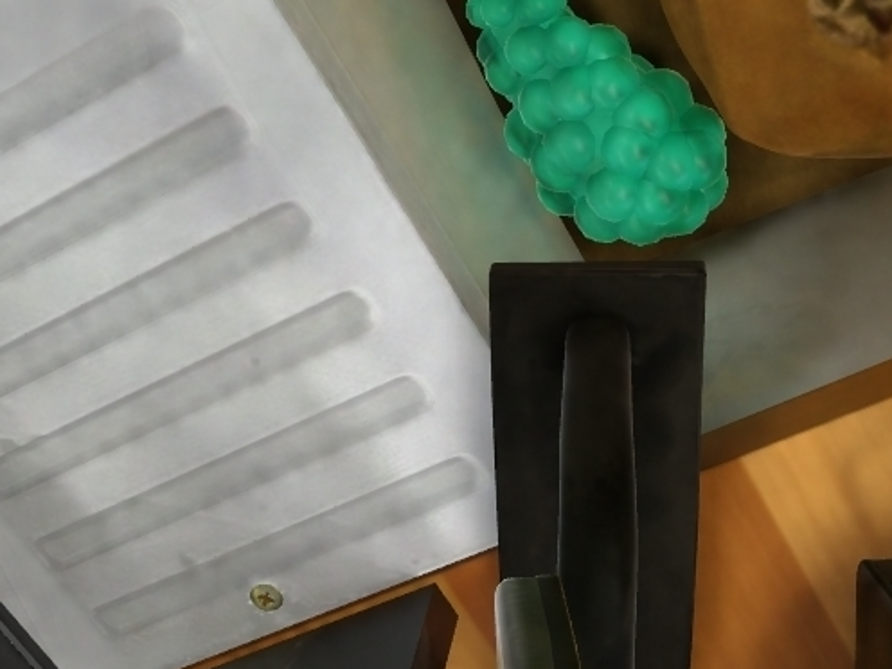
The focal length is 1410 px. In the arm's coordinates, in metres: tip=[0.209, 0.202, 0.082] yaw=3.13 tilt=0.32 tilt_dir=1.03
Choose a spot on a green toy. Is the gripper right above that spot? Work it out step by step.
Green toy: pixel (632, 180)
Where the gripper would land: (698, 350)
Gap right in the image ≈ -0.012 m
Gap up in the image ≈ -0.001 m
Image right, in the arm's axes = (cos(yaw), sin(yaw)) = (cos(3.13), sin(3.13)) = (-1.000, 0.012)
Image up, in the arm's axes = (-sin(yaw), cos(yaw)) = (-0.012, -1.000)
Move = gap right × image right + gap up × image up = -0.012 × (-1.000, 0.012) + (-0.001) × (-0.012, -1.000) = (0.012, 0.001) m
Target = tip + move = (0.209, 0.202) + (0.012, 0.001) = (0.221, 0.203) m
Length of the move = √(0.012² + 0.001²) = 0.012 m
Lined up (within 0.02 m)? 0.012 < 0.02, so yes
